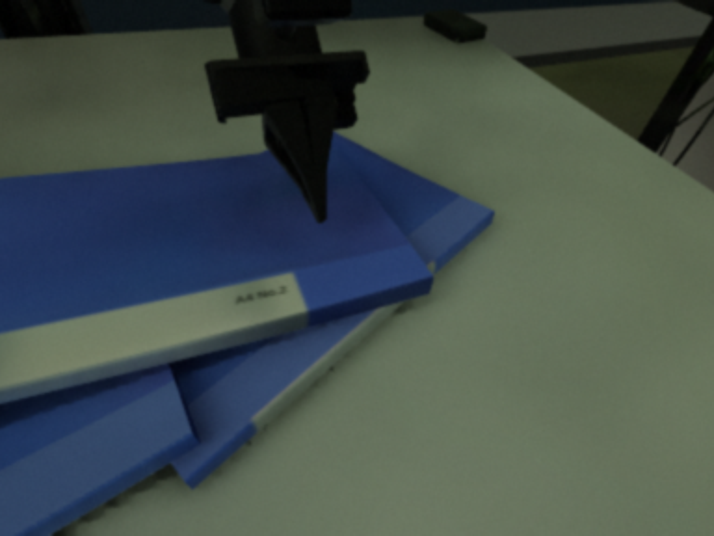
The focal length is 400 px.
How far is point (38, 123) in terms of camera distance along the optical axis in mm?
462

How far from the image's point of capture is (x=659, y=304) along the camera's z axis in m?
0.32

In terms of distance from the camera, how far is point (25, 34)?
0.66m

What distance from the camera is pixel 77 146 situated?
1.438 feet

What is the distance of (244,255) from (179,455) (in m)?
0.13

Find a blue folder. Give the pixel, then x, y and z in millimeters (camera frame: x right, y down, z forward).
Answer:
[233,386], at (-74, 72, 254)

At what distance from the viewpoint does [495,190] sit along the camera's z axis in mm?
417

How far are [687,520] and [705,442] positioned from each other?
0.189ft

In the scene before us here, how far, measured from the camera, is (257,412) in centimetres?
24.0

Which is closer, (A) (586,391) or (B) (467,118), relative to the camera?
(A) (586,391)

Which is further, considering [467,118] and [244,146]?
[467,118]

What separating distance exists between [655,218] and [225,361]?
430mm

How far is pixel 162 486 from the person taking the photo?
0.752 feet

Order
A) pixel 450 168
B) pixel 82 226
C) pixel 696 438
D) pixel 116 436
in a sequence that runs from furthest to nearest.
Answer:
pixel 450 168 → pixel 82 226 → pixel 696 438 → pixel 116 436

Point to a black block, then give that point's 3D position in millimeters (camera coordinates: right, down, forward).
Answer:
(475, 30), at (209, -417, 693)

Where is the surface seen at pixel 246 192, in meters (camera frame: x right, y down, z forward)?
(-0.095, -0.066, 0.363)

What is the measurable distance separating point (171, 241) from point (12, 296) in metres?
0.09

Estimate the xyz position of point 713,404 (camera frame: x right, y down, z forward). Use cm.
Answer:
(25.0, 9.6, 26.2)

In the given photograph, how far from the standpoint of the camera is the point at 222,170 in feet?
1.30
